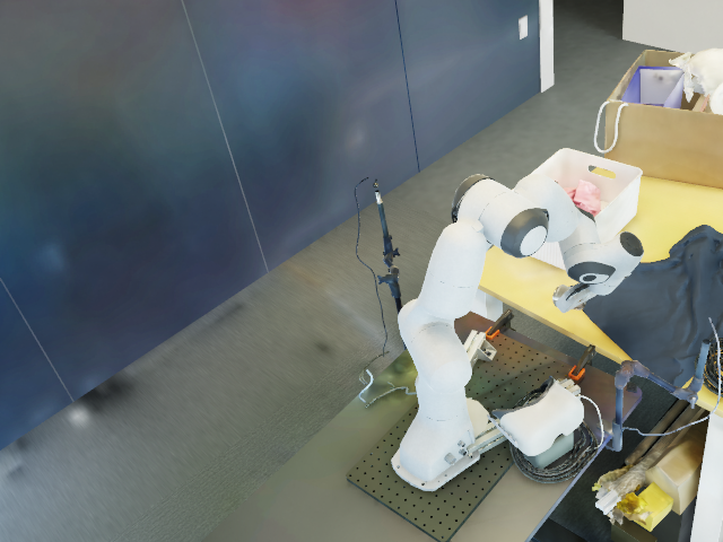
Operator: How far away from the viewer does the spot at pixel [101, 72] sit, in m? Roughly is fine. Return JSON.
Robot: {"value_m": 3.0}
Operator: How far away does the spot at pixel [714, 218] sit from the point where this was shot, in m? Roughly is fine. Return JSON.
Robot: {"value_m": 2.5}
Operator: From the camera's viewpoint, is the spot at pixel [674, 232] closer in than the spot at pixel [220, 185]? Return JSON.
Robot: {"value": true}
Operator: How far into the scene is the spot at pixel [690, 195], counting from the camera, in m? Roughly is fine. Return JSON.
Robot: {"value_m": 2.6}
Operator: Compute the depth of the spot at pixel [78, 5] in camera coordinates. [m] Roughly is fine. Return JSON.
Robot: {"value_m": 2.8}
